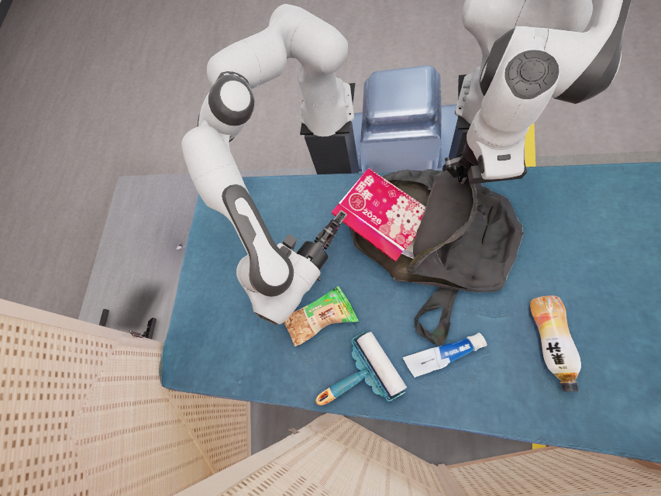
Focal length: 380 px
<question>Length of the drink bottle @ x=553, y=325?</question>
<answer>19.3 cm</answer>
<question>Camera-to-lint roller @ x=379, y=363 range?</question>
<answer>95.6 cm</answer>
<question>Give me the direct distance from the drink bottle @ x=553, y=325 to the lint roller @ x=379, y=363.</question>
<answer>40.2 cm</answer>
<question>Estimate depth: the red spiral calendar @ x=386, y=212.</question>
<answer>101.2 cm</answer>
